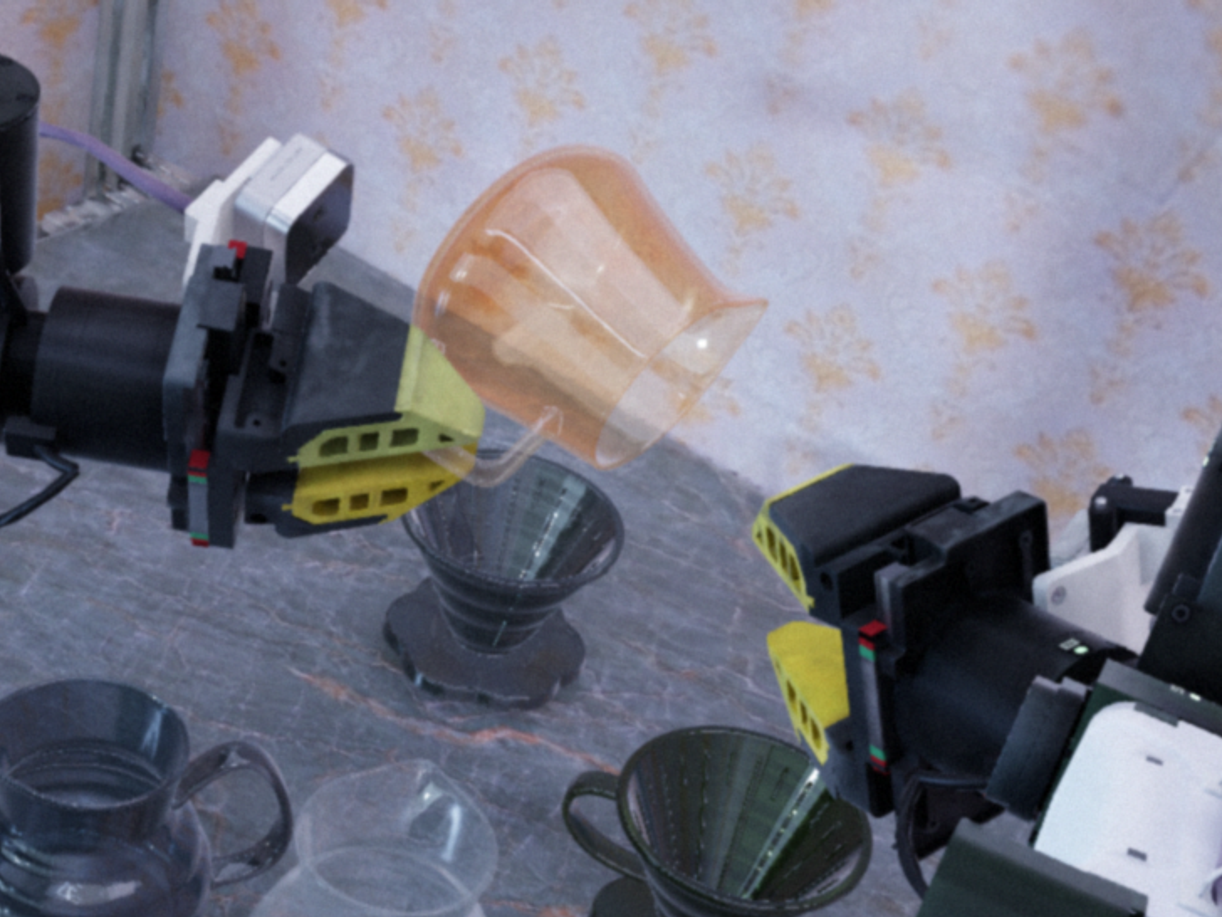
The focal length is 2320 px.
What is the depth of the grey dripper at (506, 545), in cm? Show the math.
True size ≈ 12.6 cm
Endpoints: (455, 702), (536, 455)
Apparent size = √((536 - 455)² + (702 - 455)²) = 260 px
Distance from the camera = focal length × true size / apparent size = 2320 × 12.6 / 260 = 112.4 cm
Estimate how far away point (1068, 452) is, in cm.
116.7
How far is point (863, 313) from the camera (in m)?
1.21
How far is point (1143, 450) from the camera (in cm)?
114.2
